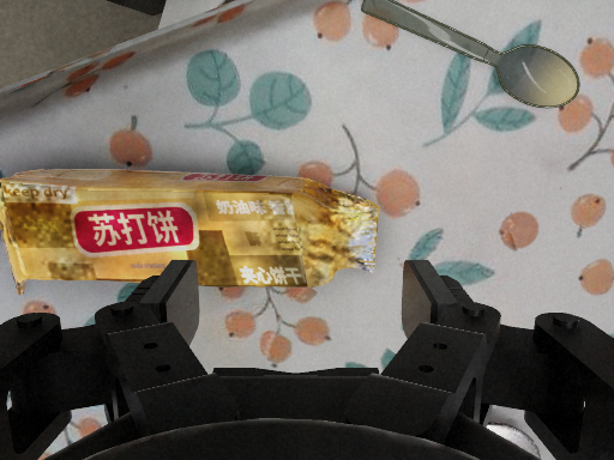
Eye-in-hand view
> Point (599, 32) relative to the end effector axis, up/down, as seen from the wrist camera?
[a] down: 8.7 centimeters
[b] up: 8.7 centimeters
[b] up: 8.7 centimeters
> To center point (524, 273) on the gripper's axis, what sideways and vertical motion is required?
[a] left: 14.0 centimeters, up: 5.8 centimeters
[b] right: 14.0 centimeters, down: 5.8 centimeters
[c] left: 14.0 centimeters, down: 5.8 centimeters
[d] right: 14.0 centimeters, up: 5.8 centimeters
[b] right: 14.0 centimeters, down: 5.8 centimeters
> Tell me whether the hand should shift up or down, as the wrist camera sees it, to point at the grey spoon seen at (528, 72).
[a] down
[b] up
[b] up
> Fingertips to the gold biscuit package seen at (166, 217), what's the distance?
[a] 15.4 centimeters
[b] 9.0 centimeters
[a] 15.4 centimeters
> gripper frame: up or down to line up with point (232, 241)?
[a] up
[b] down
[b] down
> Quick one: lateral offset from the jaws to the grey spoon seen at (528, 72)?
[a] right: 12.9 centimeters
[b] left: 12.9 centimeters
[a] right: 12.9 centimeters
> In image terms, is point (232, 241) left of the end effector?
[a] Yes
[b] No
[a] Yes
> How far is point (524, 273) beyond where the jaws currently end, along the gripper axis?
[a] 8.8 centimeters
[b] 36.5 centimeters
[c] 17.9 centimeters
[c] 17.9 centimeters
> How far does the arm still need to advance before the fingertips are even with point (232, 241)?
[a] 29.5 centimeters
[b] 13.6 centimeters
[b] 13.6 centimeters
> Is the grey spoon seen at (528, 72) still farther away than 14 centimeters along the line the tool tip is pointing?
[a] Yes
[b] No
[a] Yes
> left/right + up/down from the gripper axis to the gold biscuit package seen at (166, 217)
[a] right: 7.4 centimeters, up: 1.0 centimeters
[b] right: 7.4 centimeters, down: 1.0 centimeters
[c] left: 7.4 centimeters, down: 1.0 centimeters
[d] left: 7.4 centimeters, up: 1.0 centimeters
[c] left: 7.4 centimeters, down: 1.0 centimeters
